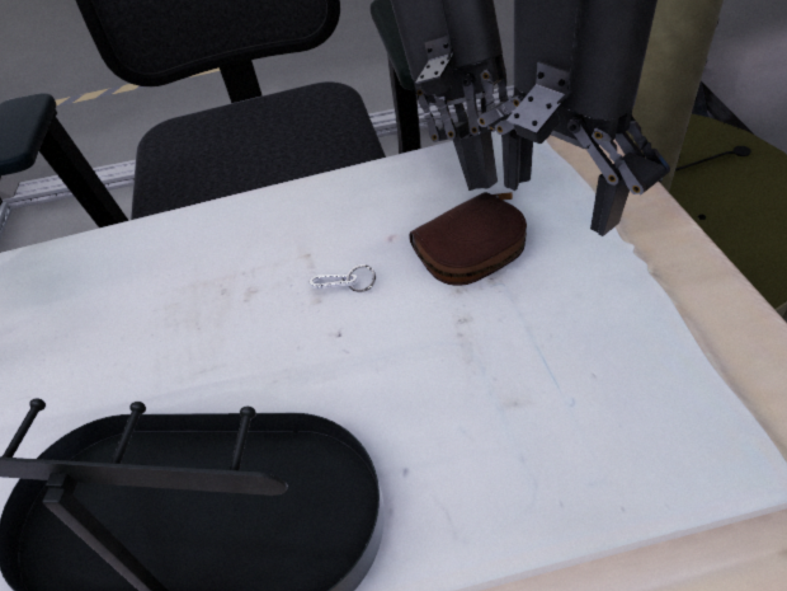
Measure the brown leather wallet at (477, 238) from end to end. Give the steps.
Actual size ≈ 11.5 cm
Edges: (424, 265), (524, 215)
Size in the image = √((524 - 424)² + (265 - 215)²) = 112 px
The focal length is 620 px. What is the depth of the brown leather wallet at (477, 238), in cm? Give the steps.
Distance from the camera = focal length · actual size / size in the image = 620 · 11.5 / 112 = 63.7 cm
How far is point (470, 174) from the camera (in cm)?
63.8
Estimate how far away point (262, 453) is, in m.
0.517
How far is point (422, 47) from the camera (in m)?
0.597
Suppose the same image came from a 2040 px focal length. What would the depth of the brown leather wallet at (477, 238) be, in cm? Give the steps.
Distance from the camera = focal length · actual size / size in the image = 2040 · 11.5 / 112 = 209.5 cm
